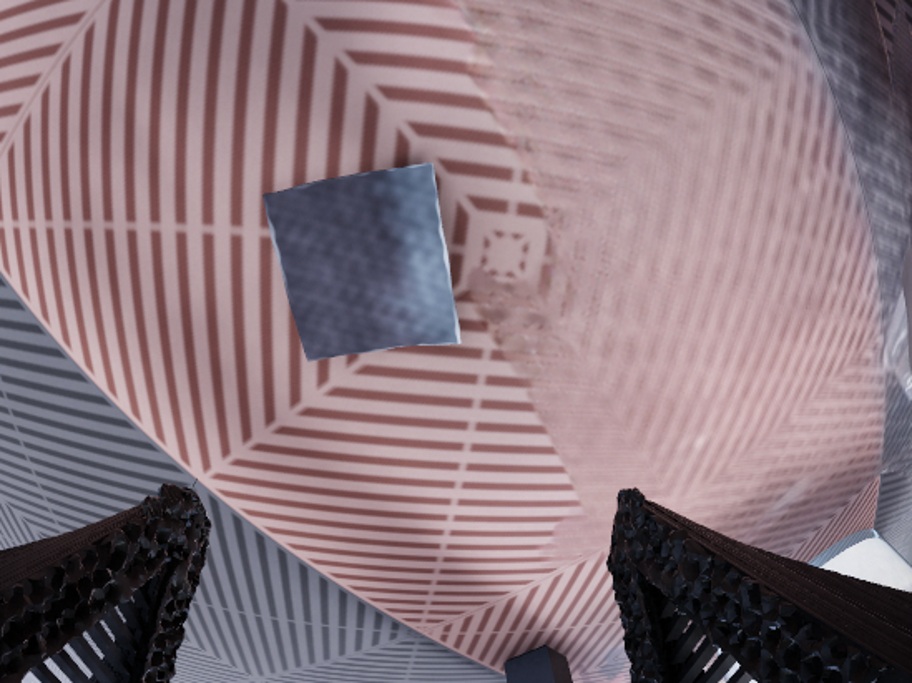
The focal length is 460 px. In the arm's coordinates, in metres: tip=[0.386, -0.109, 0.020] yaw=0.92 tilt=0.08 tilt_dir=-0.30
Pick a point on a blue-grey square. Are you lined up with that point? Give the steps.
Blue-grey square: at (387, 283)
Spot straight below the gripper: (404, 320)
Offset right in the image ≈ -0.006 m
Offset up in the image ≈ 0.017 m
Image right, in the arm's axes = (cos(yaw), sin(yaw)) = (cos(0.92), sin(0.92)) = (0.606, 0.796)
Image up, in the arm's axes = (-sin(yaw), cos(yaw)) = (-0.796, 0.606)
Move = offset right × image right + offset up × image up = -0.006 × (0.606, 0.796) + 0.017 × (-0.796, 0.606) = (-0.017, 0.006) m
Target = tip + move = (0.386, -0.109) + (-0.017, 0.006) = (0.369, -0.103) m
Length of the move = √((-0.017)² + 0.006²) = 0.018 m
Lined up (within 0.02 m)? 0.018 < 0.02, so yes
